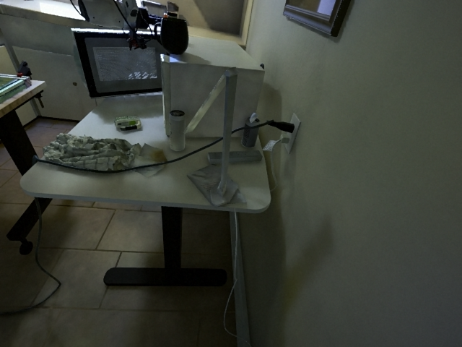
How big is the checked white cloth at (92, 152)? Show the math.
Physical size ~ 31.0 cm
Edges: (44, 147), (134, 157)
Size in pixels = sqrt((134 - 44)**2 + (157 - 147)**2) = 91 px
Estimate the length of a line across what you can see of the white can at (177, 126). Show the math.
Physical size ~ 15.7 cm
Edges: (177, 109), (177, 151)
Size in pixels = 151 - 109 = 42 px
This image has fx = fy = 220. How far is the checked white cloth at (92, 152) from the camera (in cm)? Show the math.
Depth = focal length * physical size / size in pixels = 220 * 31.0 / 91 = 74.9 cm
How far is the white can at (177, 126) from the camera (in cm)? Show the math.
Depth = focal length * physical size / size in pixels = 220 * 15.7 / 42 = 82.2 cm
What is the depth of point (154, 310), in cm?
111.5
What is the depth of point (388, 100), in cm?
35.7
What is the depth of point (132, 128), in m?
0.959
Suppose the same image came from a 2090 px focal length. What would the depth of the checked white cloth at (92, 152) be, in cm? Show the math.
Depth = focal length * physical size / size in pixels = 2090 * 31.0 / 91 = 712.0 cm
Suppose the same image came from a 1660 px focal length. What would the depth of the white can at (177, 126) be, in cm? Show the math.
Depth = focal length * physical size / size in pixels = 1660 * 15.7 / 42 = 620.5 cm
